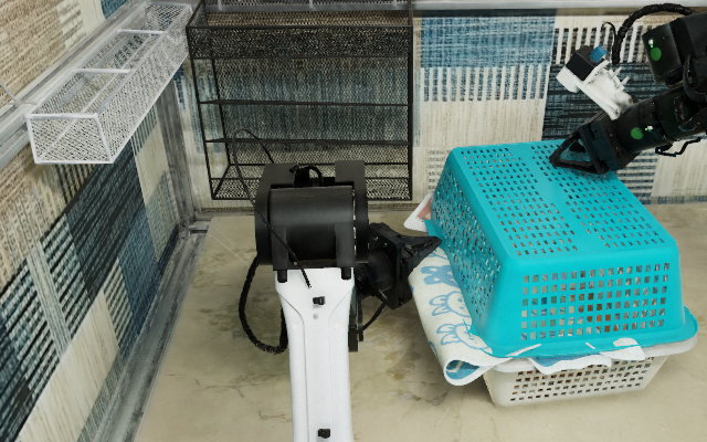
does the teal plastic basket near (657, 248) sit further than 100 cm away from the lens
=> no
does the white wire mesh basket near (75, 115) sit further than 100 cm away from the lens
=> no
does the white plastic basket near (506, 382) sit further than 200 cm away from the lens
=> no
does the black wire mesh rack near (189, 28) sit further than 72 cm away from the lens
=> yes
